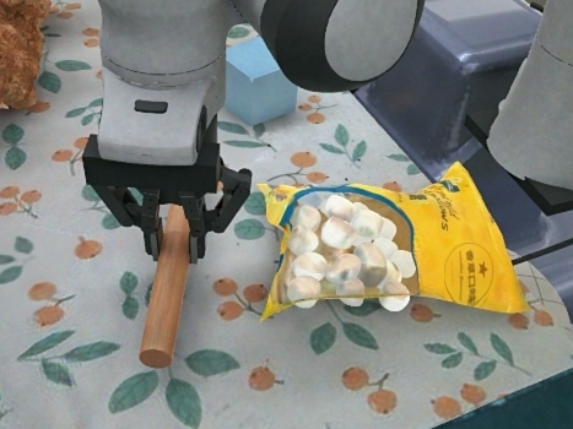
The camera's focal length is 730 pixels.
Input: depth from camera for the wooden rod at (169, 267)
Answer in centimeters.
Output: approximately 62.5 cm
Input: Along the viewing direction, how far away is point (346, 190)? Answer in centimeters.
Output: approximately 68.5 cm
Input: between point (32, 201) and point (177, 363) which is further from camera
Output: point (32, 201)
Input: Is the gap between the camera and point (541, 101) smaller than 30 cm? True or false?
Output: false
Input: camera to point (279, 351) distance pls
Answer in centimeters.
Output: approximately 62.5 cm
